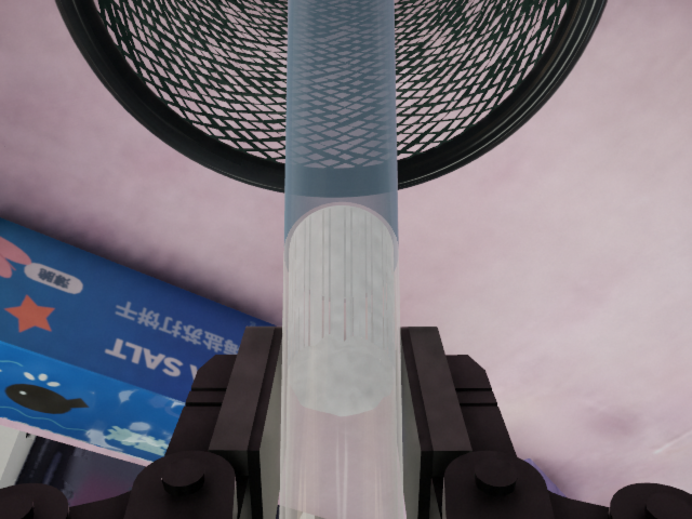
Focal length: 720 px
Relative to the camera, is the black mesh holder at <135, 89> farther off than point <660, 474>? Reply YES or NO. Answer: NO
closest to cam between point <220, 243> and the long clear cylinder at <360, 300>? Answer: The nearer one is the long clear cylinder at <360, 300>.
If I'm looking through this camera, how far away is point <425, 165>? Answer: About 13.8 cm from the camera.
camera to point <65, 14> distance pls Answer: Its depth is about 11.7 cm.
